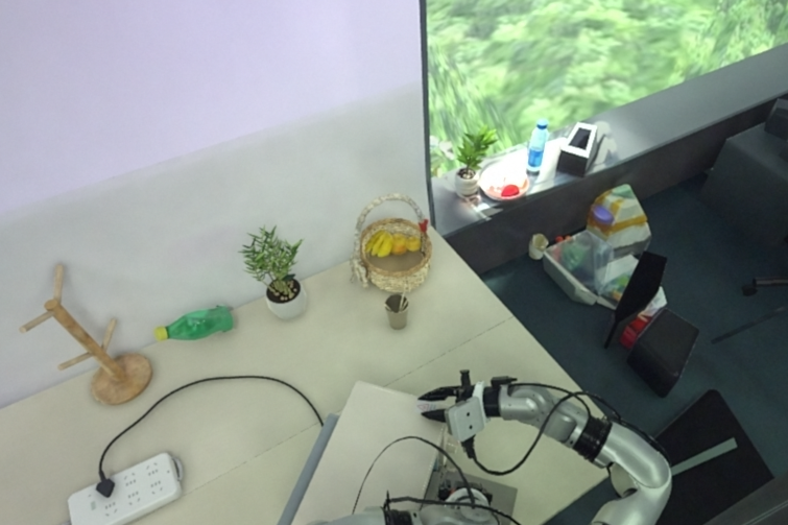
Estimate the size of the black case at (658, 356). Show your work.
Physical size ≈ 26.9 cm
Edge pixels: (643, 380), (684, 319)
Size in the image = sqrt((684 - 643)^2 + (380 - 319)^2) = 73 px
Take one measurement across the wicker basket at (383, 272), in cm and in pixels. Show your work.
Physical size ≈ 17.9 cm
Edge pixels: (354, 238), (431, 246)
Size in the image = sqrt((431 - 354)^2 + (246 - 238)^2) = 77 px
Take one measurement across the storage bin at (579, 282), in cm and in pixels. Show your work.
Physical size ≈ 26.6 cm
Edge pixels: (553, 278), (597, 237)
Size in the image = sqrt((597 - 553)^2 + (278 - 237)^2) = 60 px
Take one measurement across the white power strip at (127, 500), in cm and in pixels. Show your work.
Physical size ≈ 9.2 cm
Edge pixels: (115, 474), (136, 518)
Size in the image = sqrt((136 - 115)^2 + (518 - 474)^2) = 49 px
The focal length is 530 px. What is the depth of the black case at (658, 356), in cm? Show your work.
Depth = focal length * physical size / size in the image = 530 * 26.9 / 73 = 195.3 cm
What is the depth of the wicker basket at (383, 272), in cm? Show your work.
Depth = focal length * physical size / size in the image = 530 * 17.9 / 77 = 123.2 cm
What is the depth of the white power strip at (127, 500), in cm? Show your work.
Depth = focal length * physical size / size in the image = 530 * 9.2 / 49 = 99.5 cm
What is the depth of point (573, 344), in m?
2.085
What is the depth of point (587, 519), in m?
1.684
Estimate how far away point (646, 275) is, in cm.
204.8
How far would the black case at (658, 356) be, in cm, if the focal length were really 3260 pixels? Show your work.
Depth = focal length * physical size / size in the image = 3260 * 26.9 / 73 = 1201.3 cm
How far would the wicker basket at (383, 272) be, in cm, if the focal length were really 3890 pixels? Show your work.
Depth = focal length * physical size / size in the image = 3890 * 17.9 / 77 = 904.3 cm
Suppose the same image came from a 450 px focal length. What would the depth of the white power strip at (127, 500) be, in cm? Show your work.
Depth = focal length * physical size / size in the image = 450 * 9.2 / 49 = 84.5 cm
